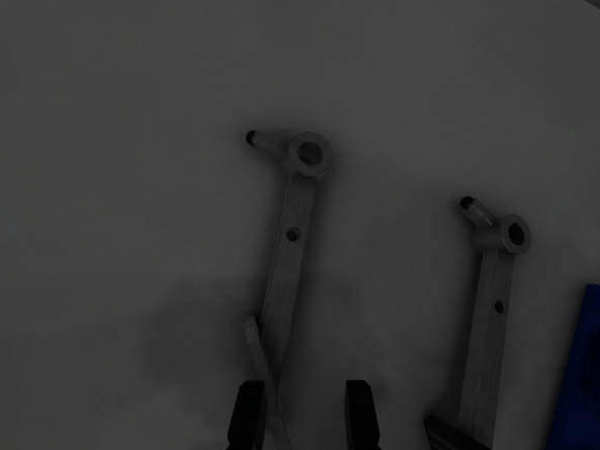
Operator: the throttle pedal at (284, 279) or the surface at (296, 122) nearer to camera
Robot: Between the throttle pedal at (284, 279) and the surface at (296, 122), the one more in the foreground is the throttle pedal at (284, 279).
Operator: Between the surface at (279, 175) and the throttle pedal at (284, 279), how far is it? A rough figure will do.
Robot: The throttle pedal at (284, 279) and the surface at (279, 175) sit about 6 cm from each other.
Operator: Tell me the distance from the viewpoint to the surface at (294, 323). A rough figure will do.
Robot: The camera is separated from the surface at (294, 323) by 16 cm.
